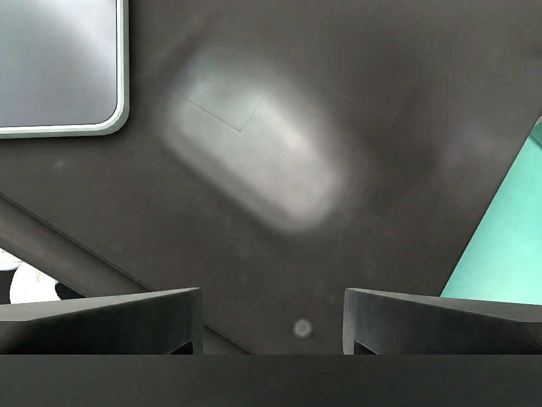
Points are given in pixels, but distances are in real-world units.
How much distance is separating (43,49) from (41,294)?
3.58 inches

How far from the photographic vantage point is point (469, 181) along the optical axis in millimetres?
175

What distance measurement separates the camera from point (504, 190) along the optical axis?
24.5 cm

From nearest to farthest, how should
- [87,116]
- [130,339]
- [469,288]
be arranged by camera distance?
[130,339]
[87,116]
[469,288]

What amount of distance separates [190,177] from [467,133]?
0.323 feet

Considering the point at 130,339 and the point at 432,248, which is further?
the point at 432,248

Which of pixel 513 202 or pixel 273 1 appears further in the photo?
pixel 513 202

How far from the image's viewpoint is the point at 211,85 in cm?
17.8

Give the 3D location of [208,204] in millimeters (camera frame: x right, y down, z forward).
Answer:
(-21, 0, 172)

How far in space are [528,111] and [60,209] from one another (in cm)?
16.6

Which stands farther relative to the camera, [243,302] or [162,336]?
[243,302]

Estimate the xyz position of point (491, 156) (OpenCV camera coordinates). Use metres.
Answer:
(0.077, -0.016, 0.176)

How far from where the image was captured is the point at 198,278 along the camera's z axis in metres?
0.17

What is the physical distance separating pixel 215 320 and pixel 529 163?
0.580 feet

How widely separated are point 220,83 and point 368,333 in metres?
0.12

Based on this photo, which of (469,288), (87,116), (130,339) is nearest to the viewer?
(130,339)

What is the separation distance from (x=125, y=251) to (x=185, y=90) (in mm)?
60

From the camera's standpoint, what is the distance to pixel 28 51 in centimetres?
16.7

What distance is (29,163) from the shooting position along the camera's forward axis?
0.565 feet

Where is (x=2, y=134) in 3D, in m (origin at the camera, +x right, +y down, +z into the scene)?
(-0.089, -0.023, 0.166)

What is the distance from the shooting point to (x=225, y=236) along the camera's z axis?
0.17 meters

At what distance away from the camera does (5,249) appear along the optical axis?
0.569ft

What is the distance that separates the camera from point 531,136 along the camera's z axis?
0.25m
